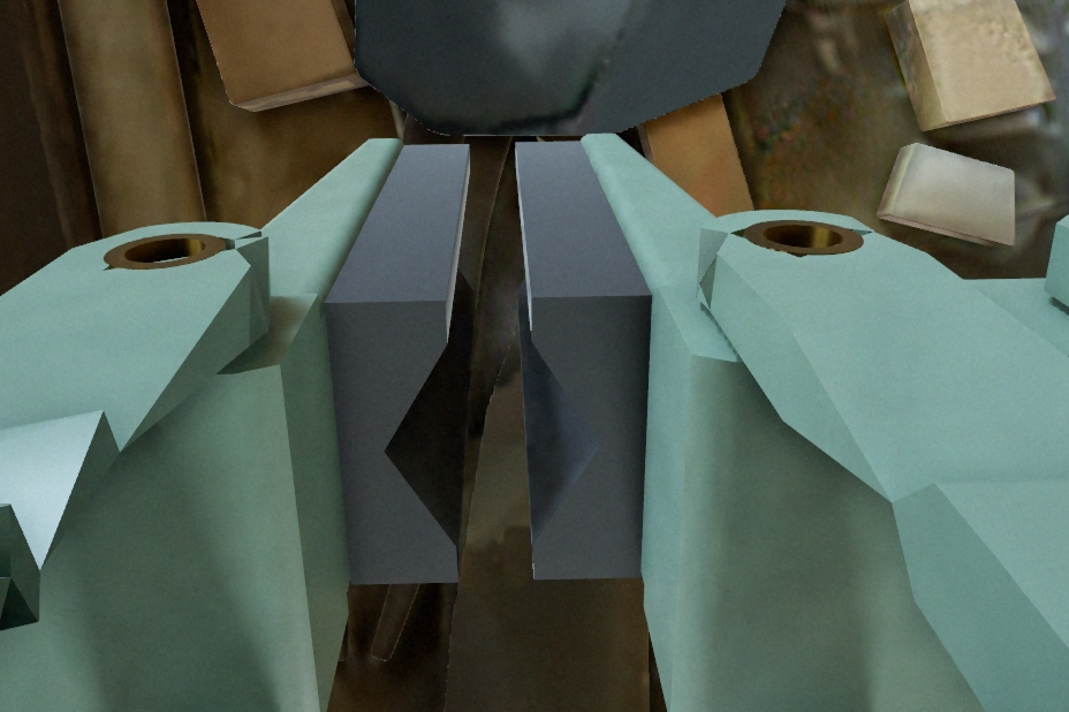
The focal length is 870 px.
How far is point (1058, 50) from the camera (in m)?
0.20
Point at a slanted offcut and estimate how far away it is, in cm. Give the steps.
Location: (950, 202)
Opposite edges: (944, 234), (964, 156)
Apparent size = sqrt((964 - 944)^2 + (234 - 156)^2) = 81 px
Physical size: about 1.8 cm
Depth = focal length * physical size / apparent size = 870 * 1.8 / 81 = 19.3 cm
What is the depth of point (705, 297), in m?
0.05
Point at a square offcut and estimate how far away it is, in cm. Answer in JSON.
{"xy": [980, 67], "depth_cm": 18.6}
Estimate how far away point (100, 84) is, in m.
0.19
